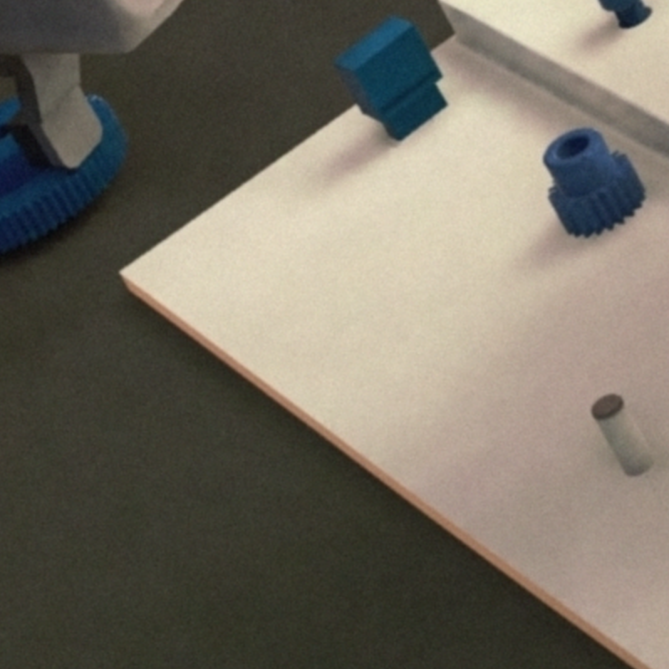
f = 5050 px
I want to know how far the blue toothed cylinder at x=599, y=193 is from the camera.
A: 578 cm
B: 345 cm
C: 206 cm
D: 123 cm
Answer: D: 123 cm
How long would a straight line from the blue toothed cylinder at x=599, y=193 to the blue small block at x=391, y=64 be?
A: 17 cm
B: 30 cm
C: 10 cm
Answer: C: 10 cm
What is the distance between the camera and the surface at x=79, y=433?
A: 84 cm
B: 129 cm
Answer: B: 129 cm
Need depth of the surface at x=326, y=359 from the camera.
A: 125 cm
B: 48 cm
C: 78 cm
Answer: A: 125 cm
How far off is the blue small block at x=391, y=64 from whoever took this picture?
A: 76 cm
B: 44 cm
C: 131 cm
D: 226 cm
Answer: C: 131 cm
How far into the scene is the surface at x=295, y=418, counting from the camera?
A: 125 cm
B: 263 cm
Answer: A: 125 cm
Has the surface at x=646, y=451 got more than 200 cm of space between it and the camera?
A: No
B: Yes
Answer: A: No
I'd like the distance from the camera to the surface at x=381, y=300.
A: 255 cm
B: 126 cm
C: 62 cm
D: 31 cm
Answer: B: 126 cm
